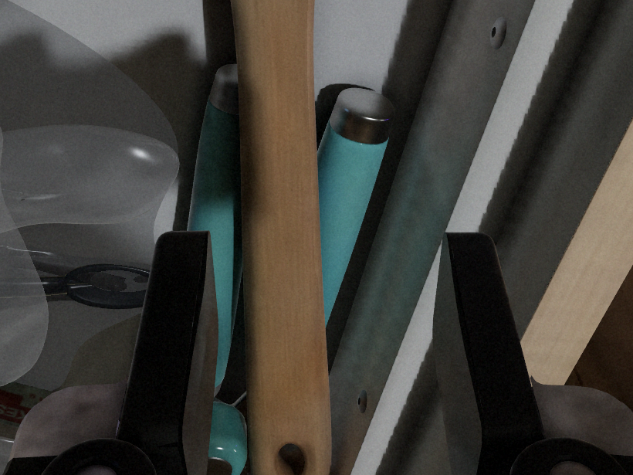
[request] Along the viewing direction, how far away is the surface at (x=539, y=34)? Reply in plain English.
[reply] The z-distance from the camera to the surface at (x=539, y=34) is 19.8 cm.
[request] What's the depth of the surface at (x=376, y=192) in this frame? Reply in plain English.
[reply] The surface at (x=376, y=192) has a depth from the camera of 28.7 cm.
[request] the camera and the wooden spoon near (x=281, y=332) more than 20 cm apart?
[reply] yes
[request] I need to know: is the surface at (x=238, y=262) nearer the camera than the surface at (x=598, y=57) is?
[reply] no
